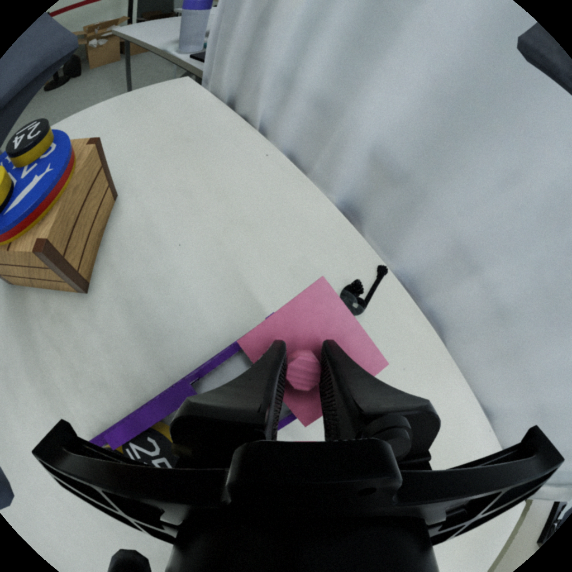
<question>What's the z-distance of the spot at (x=503, y=268) from the camera, in centimeters? No need to be exact.</question>
<answer>21</answer>
<question>Where along the depth axis is the small tin at (x=42, y=143), counting from the camera, in centimeters? No need to be exact.</question>
<answer>12</answer>
<question>I want to know how far the spot at (x=24, y=275) is from the camera. Answer in centimeters. No need to be exact.</question>
<answer>16</answer>
<question>What's the z-distance of the spot at (x=116, y=101) from the camera, in centimeters? No need to be exact.</question>
<answer>32</answer>
<question>Distance between the crate at (x=56, y=249) and the small tin at (x=42, y=143) please
Answer in centimeters. No need to be exact.</question>
<answer>10</answer>
